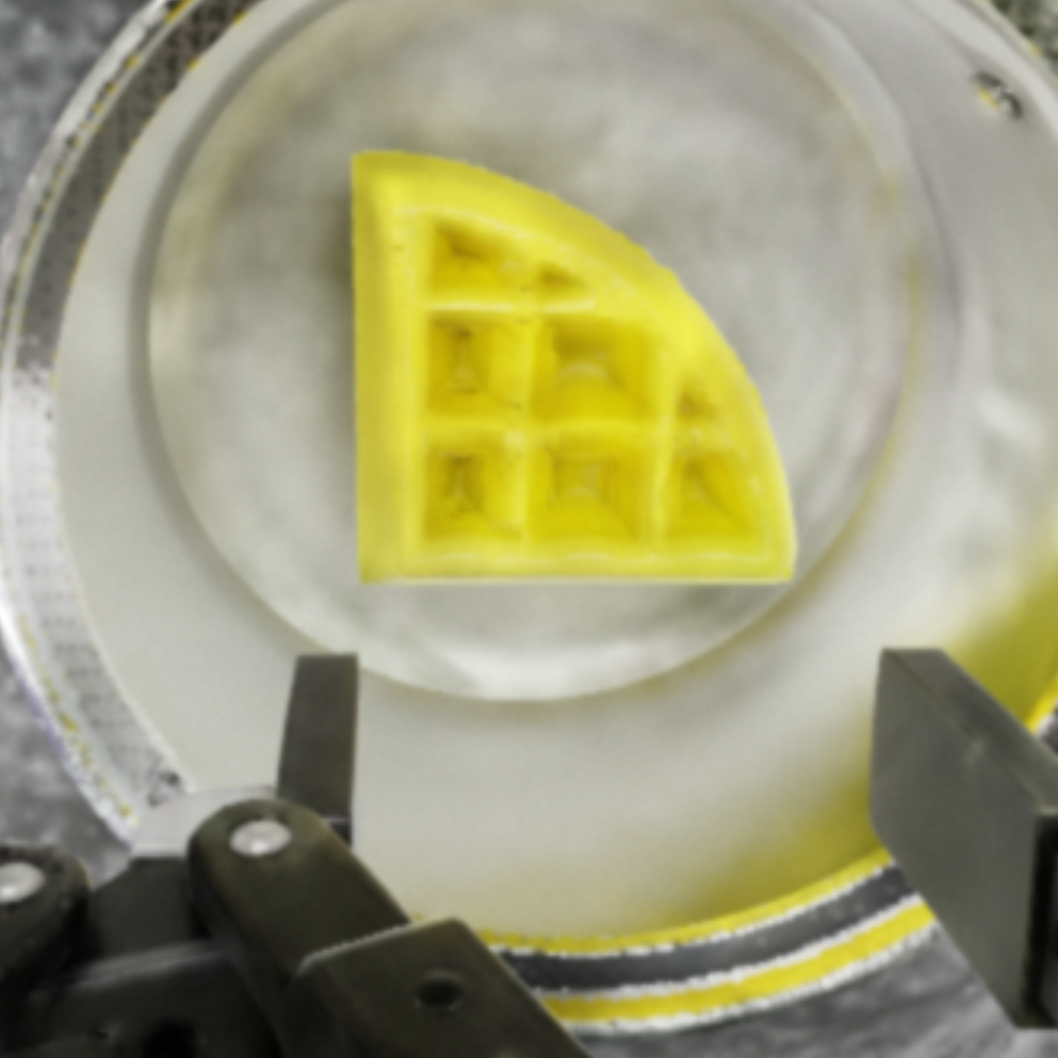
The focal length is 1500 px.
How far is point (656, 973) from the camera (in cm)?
23.0
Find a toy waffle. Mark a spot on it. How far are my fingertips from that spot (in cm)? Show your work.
Where the fingertips would meet: at (610, 716), depth ≈ 16.9 cm
Toy waffle: at (481, 327), depth ≈ 26.4 cm
Ahead = object depth - fingertip depth = 26.4 - 16.9 = 9.5 cm
Right of the fingertips ≈ -0.9 cm
Down from the fingertips ≈ -4.7 cm
Straight-line distance = √(ahead² + right² + down²) = √(9.5² + (-0.9)² + (-4.7)²) = 10.6 cm
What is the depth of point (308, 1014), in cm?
9.5
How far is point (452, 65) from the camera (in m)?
0.287
